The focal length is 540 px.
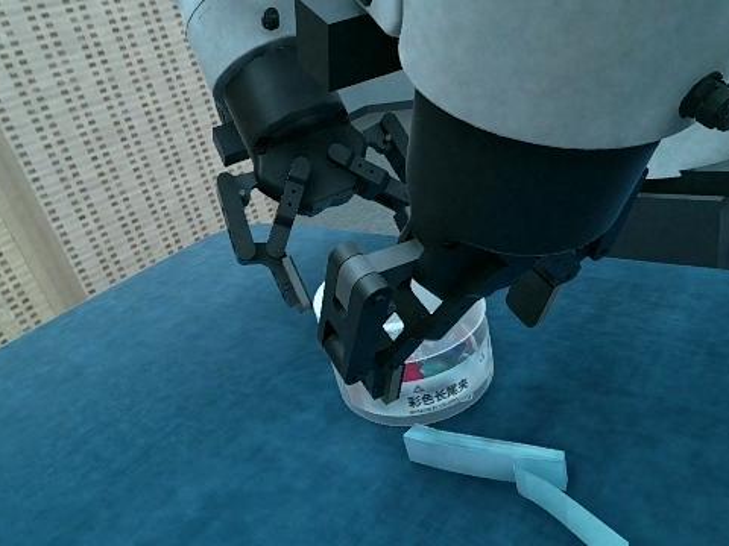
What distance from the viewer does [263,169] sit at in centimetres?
35.3

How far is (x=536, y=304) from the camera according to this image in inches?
11.15

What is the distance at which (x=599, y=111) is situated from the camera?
0.412 ft

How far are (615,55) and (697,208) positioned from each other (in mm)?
442

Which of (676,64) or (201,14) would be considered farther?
(201,14)

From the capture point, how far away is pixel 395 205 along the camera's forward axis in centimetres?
38.8

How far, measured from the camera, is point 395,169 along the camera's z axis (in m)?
0.400

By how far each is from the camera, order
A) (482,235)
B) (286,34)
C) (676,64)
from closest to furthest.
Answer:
(676,64)
(482,235)
(286,34)

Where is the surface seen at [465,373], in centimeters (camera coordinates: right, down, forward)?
(5.5, 5.5, 30.0)

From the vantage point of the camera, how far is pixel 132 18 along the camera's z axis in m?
0.926

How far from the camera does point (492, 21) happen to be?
11.9cm

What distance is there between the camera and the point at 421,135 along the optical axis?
16.8 cm

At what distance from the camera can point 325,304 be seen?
0.682 ft

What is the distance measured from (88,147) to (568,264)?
0.908 meters

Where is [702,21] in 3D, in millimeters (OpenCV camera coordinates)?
(67, -50, 112)

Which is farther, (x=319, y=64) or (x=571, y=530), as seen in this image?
(x=571, y=530)

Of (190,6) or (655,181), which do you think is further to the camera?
(655,181)

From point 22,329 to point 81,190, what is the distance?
25.8 centimetres

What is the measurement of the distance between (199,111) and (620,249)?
81.4cm

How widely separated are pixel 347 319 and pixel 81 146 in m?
0.890

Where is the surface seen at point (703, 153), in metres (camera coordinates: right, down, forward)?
(0.293, -0.103, 0.488)

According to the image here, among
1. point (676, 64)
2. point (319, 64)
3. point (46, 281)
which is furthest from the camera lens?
point (46, 281)

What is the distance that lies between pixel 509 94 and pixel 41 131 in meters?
0.944
